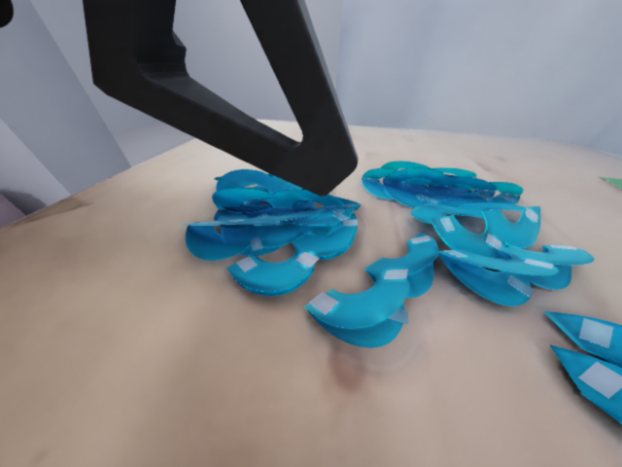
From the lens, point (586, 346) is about 81 millimeters away.
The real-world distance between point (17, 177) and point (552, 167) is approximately 1469 millimeters.
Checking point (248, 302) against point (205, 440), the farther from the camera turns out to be point (248, 302).
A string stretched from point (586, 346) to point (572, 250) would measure 63 millimeters.
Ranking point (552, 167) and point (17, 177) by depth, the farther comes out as point (17, 177).
